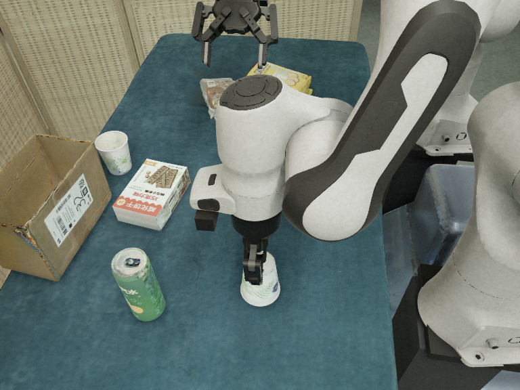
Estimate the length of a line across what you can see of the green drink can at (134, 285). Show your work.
Physical span ≈ 5.4 cm
Endpoints: (122, 292), (154, 276)
Span in pixels = sqrt((154 - 122)^2 + (292 - 276)^2) = 36 px
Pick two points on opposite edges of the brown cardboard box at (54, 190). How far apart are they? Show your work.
Physical span ≈ 27.6 cm
Endpoints: (44, 278), (61, 137)
Span in pixels = sqrt((61 - 44)^2 + (278 - 137)^2) = 142 px
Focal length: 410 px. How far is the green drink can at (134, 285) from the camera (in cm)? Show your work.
Depth = focal length * physical span / span in pixels = 410 * 5.4 / 36 = 61.5 cm
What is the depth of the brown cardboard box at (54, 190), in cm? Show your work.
Depth = focal length * physical span / span in pixels = 410 * 27.6 / 142 = 79.7 cm
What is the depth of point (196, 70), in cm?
129.1
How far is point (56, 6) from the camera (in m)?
1.61
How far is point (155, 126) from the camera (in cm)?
109.5
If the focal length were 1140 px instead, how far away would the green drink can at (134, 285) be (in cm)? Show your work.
Depth = focal length * physical span / span in pixels = 1140 * 5.4 / 36 = 171.0 cm
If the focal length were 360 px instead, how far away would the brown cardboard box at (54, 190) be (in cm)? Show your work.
Depth = focal length * physical span / span in pixels = 360 * 27.6 / 142 = 70.0 cm
